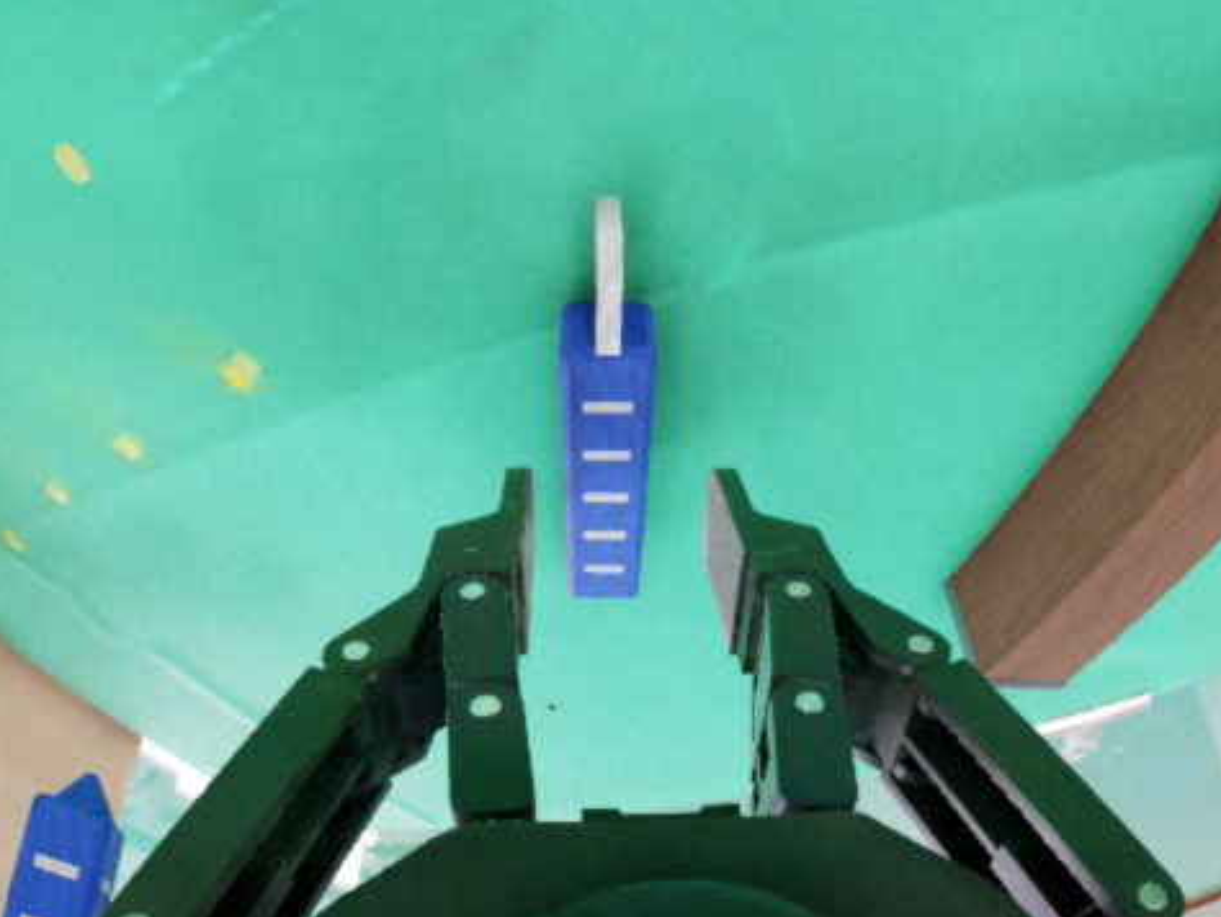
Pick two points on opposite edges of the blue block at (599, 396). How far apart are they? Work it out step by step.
True size ≈ 2.0 cm
Edges: (561, 396), (653, 396)
Apparent size = 653 - 561 = 92 px
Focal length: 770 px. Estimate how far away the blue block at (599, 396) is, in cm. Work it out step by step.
Distance from the camera = focal length · true size / apparent size = 770 · 2.0 / 92 = 16.7 cm
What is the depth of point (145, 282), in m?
0.171
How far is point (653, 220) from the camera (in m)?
0.159
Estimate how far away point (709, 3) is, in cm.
12.3
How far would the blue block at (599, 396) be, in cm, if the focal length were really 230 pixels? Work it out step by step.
Distance from the camera = focal length · true size / apparent size = 230 · 2.0 / 92 = 5.0 cm
